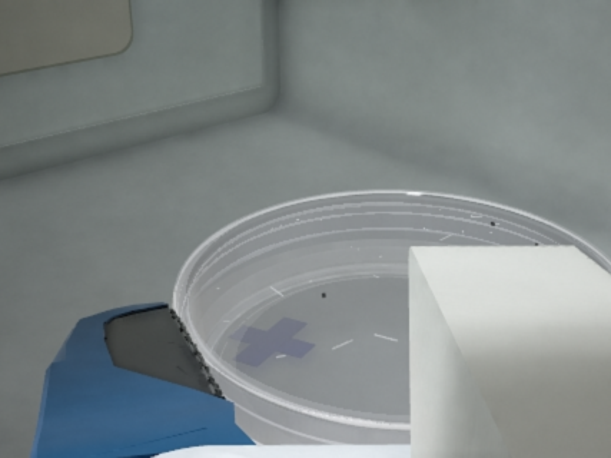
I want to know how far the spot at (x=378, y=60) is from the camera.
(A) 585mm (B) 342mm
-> B
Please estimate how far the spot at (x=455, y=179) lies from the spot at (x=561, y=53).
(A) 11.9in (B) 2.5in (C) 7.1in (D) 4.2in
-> B
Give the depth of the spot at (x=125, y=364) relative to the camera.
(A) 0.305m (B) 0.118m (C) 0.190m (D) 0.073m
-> B
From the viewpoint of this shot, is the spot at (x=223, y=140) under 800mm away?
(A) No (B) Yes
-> B
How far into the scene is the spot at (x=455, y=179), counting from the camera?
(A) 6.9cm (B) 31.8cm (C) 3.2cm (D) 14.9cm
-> B
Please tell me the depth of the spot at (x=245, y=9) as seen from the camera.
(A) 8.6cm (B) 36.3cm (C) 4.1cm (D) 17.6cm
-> B
